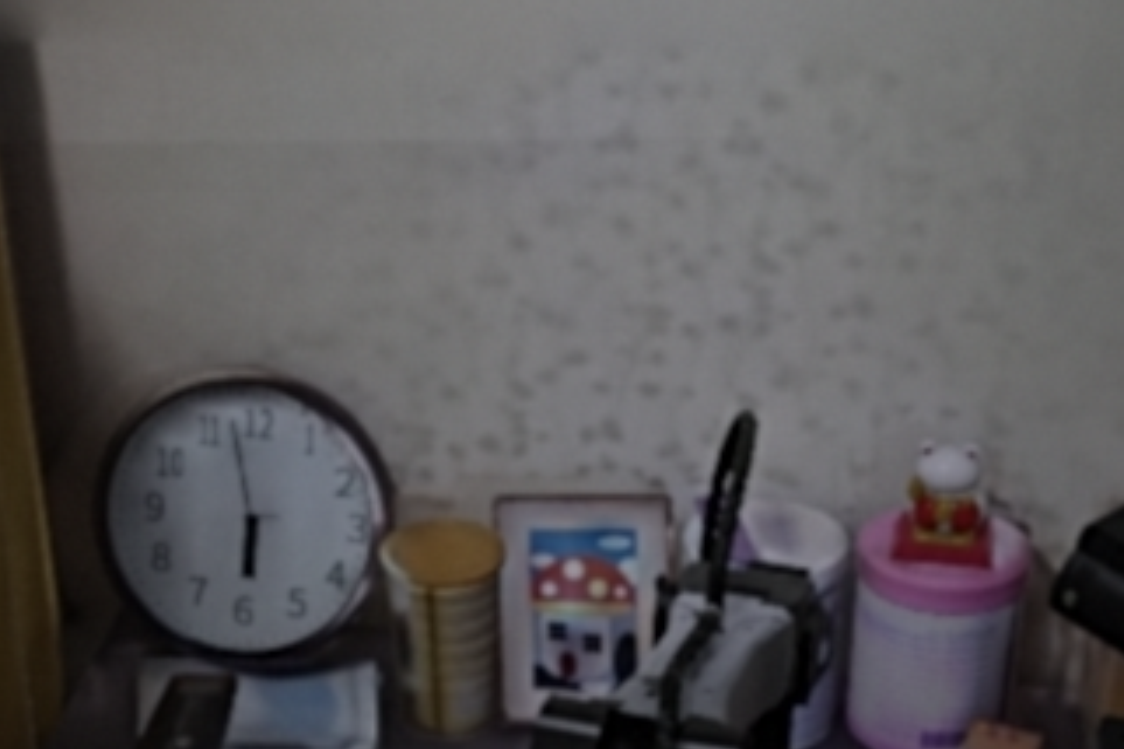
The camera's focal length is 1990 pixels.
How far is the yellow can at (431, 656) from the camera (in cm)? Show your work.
True size ≈ 8.3 cm
Edge pixels: (396, 656), (496, 656)
Apparent size = 496 − 396 = 100 px
Depth = focal length × true size / apparent size = 1990 × 8.3 / 100 = 165.2 cm
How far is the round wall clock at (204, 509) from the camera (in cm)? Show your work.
True size ≈ 27.6 cm
Edge pixels: (91, 506), (395, 516)
Apparent size = √((395 − 91)² + (516 − 506)²) = 304 px
Depth = focal length × true size / apparent size = 1990 × 27.6 / 304 = 180.7 cm
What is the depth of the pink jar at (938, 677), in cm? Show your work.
True size ≈ 12.4 cm
Edge pixels: (851, 668), (1011, 685)
Apparent size = √((1011 − 851)² + (685 − 668)²) = 161 px
Depth = focal length × true size / apparent size = 1990 × 12.4 / 161 = 153.3 cm
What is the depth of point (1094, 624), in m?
1.097
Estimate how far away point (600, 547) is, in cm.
166.7
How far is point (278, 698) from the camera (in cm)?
170.3
